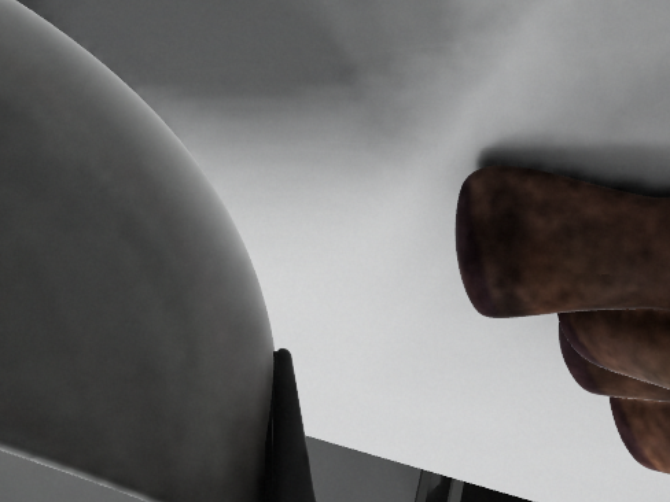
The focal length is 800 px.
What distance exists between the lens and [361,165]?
0.217 metres

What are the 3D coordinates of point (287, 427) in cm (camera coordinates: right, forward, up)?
(-0.7, 11.6, -2.6)

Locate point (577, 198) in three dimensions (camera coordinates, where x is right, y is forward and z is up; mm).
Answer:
(56, 183, 12)

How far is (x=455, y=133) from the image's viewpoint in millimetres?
192

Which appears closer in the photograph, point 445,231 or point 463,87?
point 463,87

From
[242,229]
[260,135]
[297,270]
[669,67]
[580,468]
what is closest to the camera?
[669,67]

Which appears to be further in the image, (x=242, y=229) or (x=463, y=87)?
(x=242, y=229)

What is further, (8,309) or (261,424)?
(261,424)

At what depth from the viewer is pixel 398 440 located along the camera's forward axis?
1.742ft

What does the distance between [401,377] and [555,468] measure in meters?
0.154

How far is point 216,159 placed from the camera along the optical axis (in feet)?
0.773

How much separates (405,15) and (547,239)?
5.9 cm

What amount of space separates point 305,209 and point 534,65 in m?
0.104

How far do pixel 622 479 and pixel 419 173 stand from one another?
1.088 feet

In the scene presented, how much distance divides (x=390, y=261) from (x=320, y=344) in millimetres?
119

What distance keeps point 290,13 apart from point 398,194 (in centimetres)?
7.3

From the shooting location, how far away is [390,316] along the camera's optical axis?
1.042ft

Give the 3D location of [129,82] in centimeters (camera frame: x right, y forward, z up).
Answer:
(-5.4, 20.9, 4.4)

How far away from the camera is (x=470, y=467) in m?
0.548

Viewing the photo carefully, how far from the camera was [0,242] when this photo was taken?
0.077 meters

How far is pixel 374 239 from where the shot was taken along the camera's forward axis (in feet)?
0.843

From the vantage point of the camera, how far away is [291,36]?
6.86 inches

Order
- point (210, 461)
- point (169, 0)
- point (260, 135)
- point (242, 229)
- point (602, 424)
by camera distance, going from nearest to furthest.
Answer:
point (210, 461), point (169, 0), point (260, 135), point (242, 229), point (602, 424)
